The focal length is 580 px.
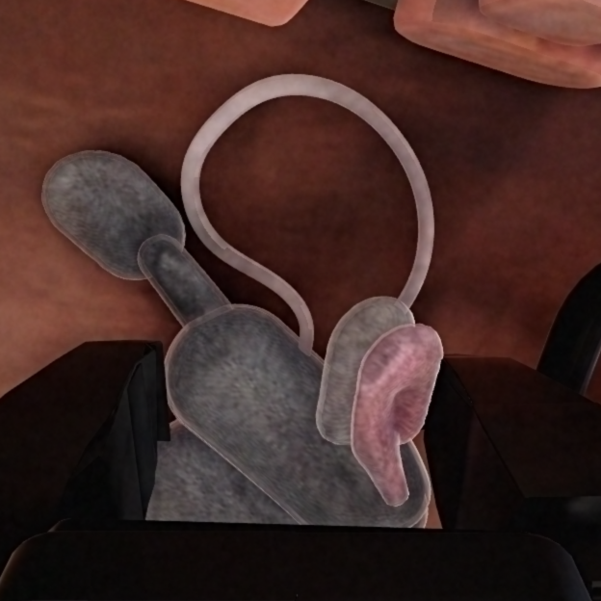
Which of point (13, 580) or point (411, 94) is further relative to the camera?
point (411, 94)

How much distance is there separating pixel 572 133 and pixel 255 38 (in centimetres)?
6.9

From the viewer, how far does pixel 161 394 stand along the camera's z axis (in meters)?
0.094

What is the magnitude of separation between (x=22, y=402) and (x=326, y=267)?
0.220ft

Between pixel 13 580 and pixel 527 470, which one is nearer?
pixel 13 580

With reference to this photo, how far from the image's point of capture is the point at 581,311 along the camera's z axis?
0.295ft

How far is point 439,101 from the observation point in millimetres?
116

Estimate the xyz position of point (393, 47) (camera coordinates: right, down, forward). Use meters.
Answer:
(0.018, -0.048, 0.111)

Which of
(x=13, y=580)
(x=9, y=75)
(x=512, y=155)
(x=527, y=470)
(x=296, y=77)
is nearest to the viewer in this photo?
(x=13, y=580)

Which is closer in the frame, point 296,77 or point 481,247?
point 296,77

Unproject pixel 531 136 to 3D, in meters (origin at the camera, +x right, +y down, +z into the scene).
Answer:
(0.048, -0.034, 0.122)

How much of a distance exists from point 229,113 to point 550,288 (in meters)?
0.088

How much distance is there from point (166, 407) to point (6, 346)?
0.130 ft

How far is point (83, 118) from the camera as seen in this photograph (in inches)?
4.08

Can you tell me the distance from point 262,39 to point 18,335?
0.238 feet

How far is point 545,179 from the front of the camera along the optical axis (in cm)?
12.5

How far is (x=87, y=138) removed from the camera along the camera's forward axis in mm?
105

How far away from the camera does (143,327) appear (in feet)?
0.385

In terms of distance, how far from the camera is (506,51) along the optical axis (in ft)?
0.282

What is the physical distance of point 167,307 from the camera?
0.384ft

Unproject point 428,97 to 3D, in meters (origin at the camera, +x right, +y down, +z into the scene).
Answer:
(0.025, -0.040, 0.115)

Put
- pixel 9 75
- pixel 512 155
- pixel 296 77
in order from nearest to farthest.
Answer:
pixel 296 77, pixel 9 75, pixel 512 155

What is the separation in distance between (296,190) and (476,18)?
0.152 ft
